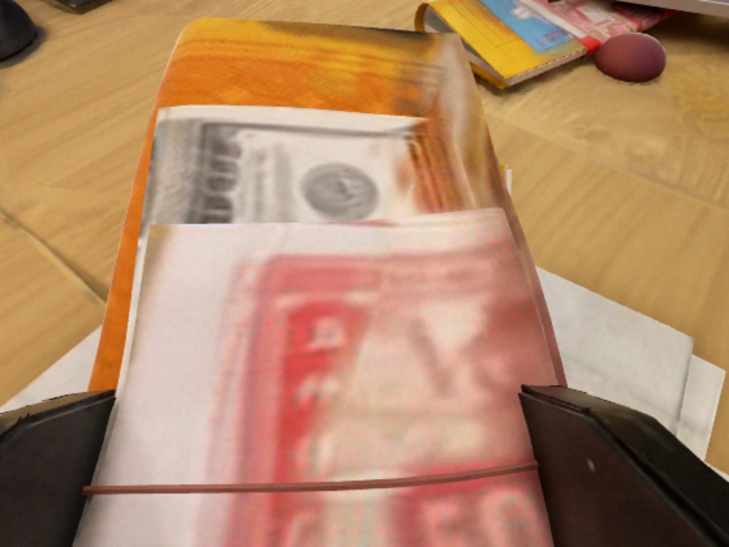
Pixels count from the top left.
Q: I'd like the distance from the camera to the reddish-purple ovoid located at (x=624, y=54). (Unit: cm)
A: It's 24.0 cm away.
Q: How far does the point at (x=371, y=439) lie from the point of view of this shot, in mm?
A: Roughly 61 mm from the viewpoint.
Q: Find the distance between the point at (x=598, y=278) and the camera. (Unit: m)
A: Roughly 0.165 m.
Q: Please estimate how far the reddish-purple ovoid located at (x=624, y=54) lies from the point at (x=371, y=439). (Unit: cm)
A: About 27.6 cm, straight-line.
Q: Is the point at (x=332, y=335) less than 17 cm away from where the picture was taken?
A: yes
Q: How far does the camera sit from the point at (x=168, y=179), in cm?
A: 8.2 cm from the camera.
